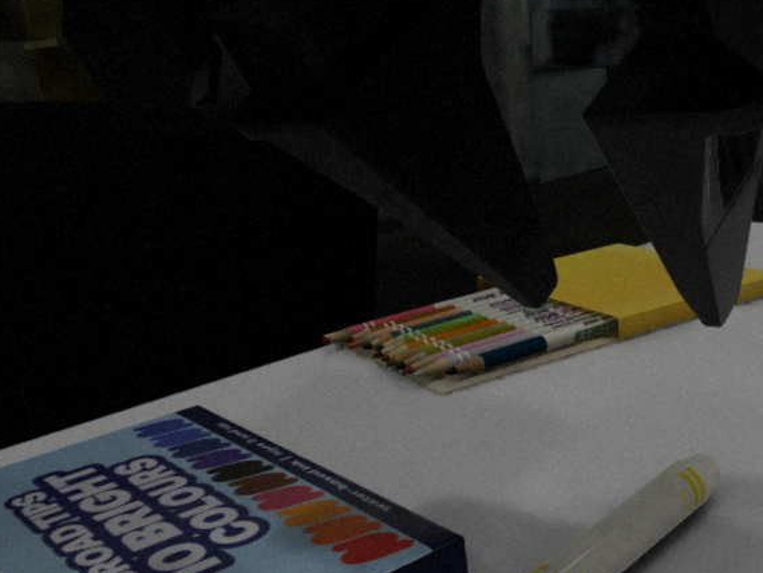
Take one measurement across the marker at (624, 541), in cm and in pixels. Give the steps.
Actual size ≈ 1.4 cm
Edge pixels: (603, 515), (638, 558)
Size in the image = √((638 − 603)² + (558 − 515)²) = 55 px
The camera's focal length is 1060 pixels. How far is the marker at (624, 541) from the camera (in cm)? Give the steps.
Distance from the camera = focal length × actual size ÷ size in the image = 1060 × 1.4 ÷ 55 = 27.0 cm
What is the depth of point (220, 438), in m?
0.353
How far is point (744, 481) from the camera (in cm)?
32.4
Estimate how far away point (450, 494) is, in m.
0.337
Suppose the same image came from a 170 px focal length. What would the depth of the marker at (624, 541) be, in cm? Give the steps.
Distance from the camera = focal length × actual size ÷ size in the image = 170 × 1.4 ÷ 55 = 4.3 cm
